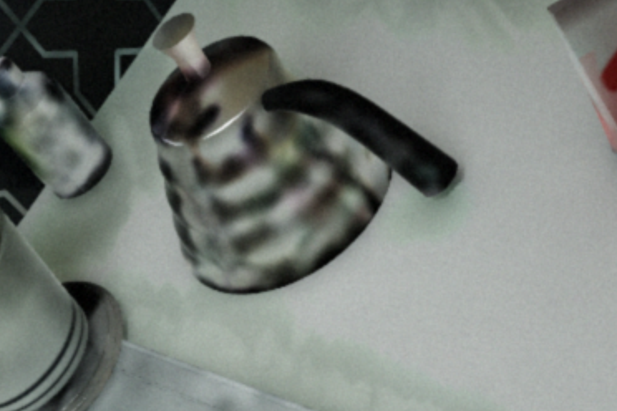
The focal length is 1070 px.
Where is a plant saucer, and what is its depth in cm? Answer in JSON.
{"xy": [95, 300], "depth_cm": 76.1}
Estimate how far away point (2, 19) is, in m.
0.829
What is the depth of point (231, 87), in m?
0.637
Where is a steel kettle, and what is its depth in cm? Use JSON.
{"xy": [276, 156], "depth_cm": 64.5}
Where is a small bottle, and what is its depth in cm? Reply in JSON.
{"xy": [25, 118], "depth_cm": 80.3}
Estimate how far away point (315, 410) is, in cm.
61.8
